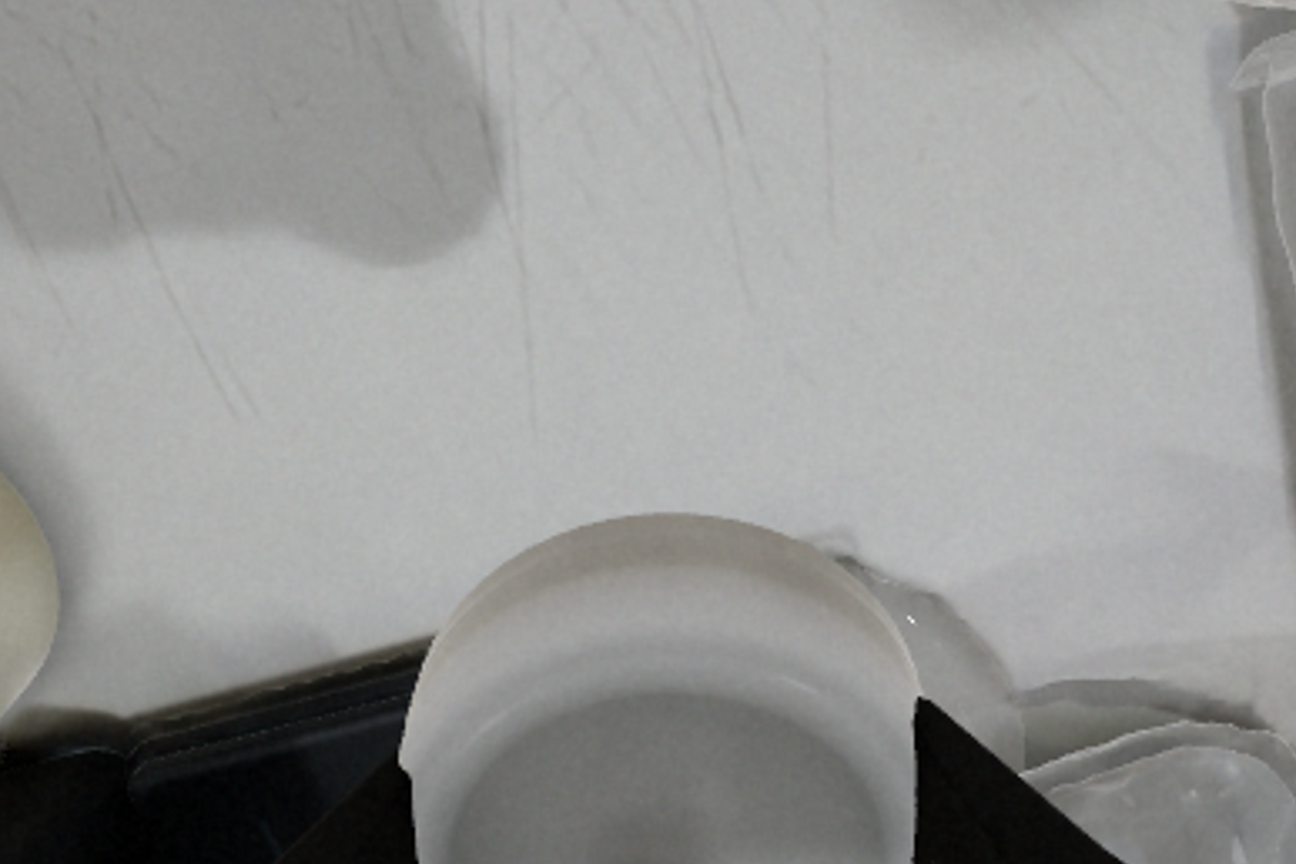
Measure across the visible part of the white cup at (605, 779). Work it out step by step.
Actual size: about 4.5 cm
Edge pixels: (402, 768), (914, 797)
Apparent size = sqrt((914 - 402)^2 + (797 - 768)^2) = 513 px
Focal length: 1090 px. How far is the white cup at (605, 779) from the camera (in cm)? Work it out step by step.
Distance from the camera = focal length * actual size / apparent size = 1090 * 4.5 / 513 = 9.6 cm
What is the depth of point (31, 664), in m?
0.30
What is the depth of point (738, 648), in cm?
9.2
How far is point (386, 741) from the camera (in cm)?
29.9
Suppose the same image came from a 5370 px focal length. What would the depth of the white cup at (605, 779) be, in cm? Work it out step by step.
Distance from the camera = focal length * actual size / apparent size = 5370 * 4.5 / 513 = 47.1 cm
